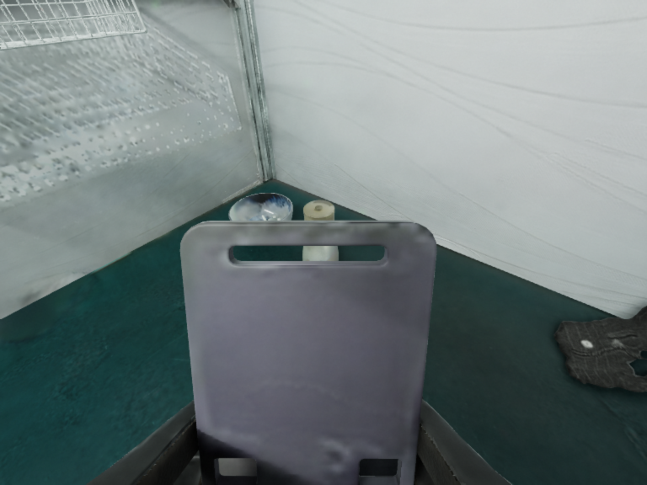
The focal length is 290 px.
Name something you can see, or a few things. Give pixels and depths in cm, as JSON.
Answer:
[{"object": "white wire basket", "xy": [145, 28], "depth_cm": 32.8}, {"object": "dark grey shirt", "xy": [586, 341], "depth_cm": 37.3}]

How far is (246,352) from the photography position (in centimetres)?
6.6

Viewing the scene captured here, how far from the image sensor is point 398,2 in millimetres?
411

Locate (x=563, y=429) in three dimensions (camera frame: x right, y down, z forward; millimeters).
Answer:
(250, 195, 308)

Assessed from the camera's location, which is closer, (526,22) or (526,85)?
(526,22)

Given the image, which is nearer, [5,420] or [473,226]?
[5,420]

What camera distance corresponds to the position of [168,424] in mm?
70

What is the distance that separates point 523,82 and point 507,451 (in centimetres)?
42.3

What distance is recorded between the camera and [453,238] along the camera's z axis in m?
0.552

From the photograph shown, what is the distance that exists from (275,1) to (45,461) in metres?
0.718

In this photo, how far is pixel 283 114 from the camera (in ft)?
2.168

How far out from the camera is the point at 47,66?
1.322 ft

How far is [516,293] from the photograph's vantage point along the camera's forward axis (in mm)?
451

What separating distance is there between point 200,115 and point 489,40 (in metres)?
0.510

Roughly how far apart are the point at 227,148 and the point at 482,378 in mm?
644

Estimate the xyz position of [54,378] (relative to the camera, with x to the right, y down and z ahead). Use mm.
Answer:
(-328, 166, 359)

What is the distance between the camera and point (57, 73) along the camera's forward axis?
16.28 inches

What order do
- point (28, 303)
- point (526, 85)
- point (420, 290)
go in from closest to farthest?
point (420, 290)
point (526, 85)
point (28, 303)
